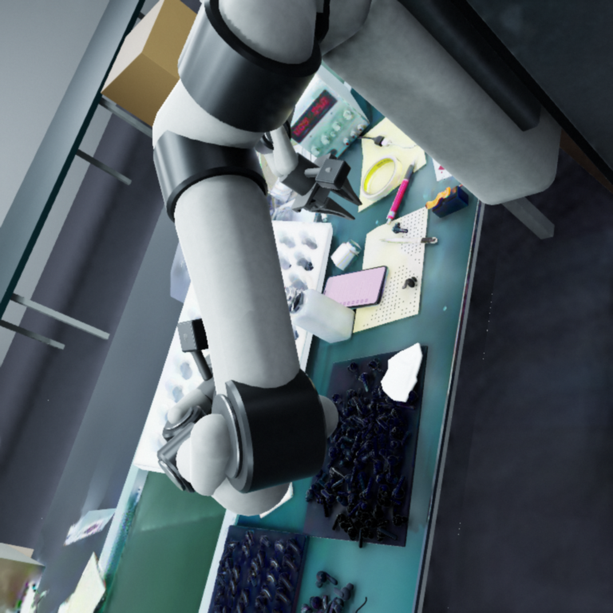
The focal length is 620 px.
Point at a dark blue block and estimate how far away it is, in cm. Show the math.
Location: (450, 199)
Edges: (431, 208), (466, 193)
Apparent size = √((466 − 431)² + (208 − 193)²) = 38 px
True size ≈ 6.0 cm
Distance from the camera = focal length × true size ÷ apparent size = 620 × 6.0 ÷ 38 = 97.9 cm
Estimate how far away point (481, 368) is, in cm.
177.5
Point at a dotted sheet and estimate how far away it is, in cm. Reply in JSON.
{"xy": [386, 254], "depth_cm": 110.3}
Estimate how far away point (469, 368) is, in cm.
180.7
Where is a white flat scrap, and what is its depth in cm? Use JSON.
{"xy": [394, 380], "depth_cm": 93.2}
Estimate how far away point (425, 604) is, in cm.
159.7
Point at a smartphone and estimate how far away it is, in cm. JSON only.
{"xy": [364, 291], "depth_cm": 109.2}
